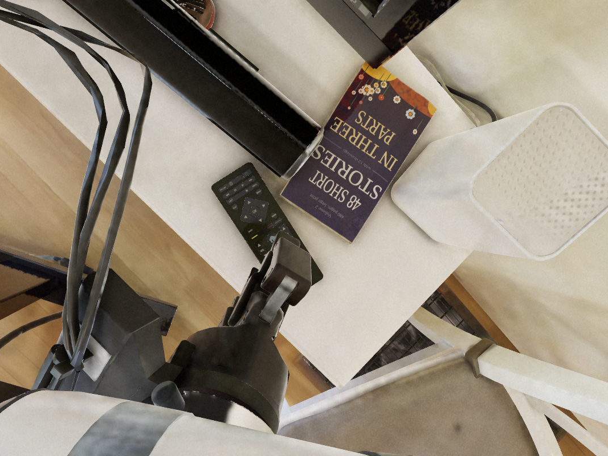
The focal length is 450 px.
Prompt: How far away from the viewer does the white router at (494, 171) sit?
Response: ~37.2cm

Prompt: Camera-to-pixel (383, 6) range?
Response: ~39.3cm

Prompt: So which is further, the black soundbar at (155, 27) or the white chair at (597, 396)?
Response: the white chair

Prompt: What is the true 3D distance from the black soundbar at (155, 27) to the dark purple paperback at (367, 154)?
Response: ~26.0cm

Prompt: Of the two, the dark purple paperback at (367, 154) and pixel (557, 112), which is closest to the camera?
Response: pixel (557, 112)

